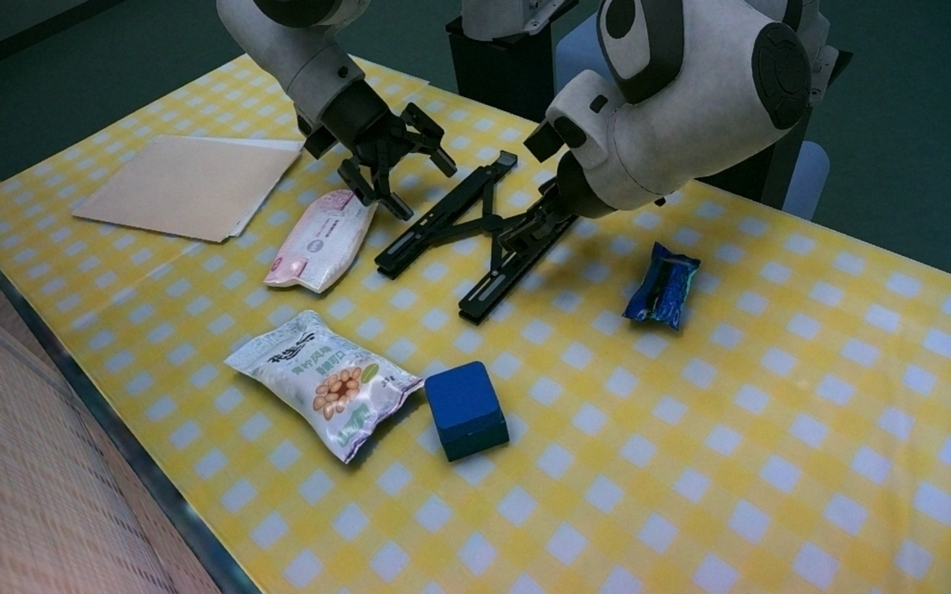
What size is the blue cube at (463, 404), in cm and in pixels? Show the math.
Actual size ≈ 8.2 cm
Endpoints: (451, 369), (480, 450)
Size in the image = √((480 - 451)² + (450 - 369)²) = 86 px
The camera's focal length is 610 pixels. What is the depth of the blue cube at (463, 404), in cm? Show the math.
Distance = focal length × actual size / size in the image = 610 × 8.2 / 86 = 58.2 cm
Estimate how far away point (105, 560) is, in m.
0.49
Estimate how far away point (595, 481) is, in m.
0.55
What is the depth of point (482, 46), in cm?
113.1
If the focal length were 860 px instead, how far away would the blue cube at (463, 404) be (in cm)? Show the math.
Distance = focal length × actual size / size in the image = 860 × 8.2 / 86 = 82.0 cm
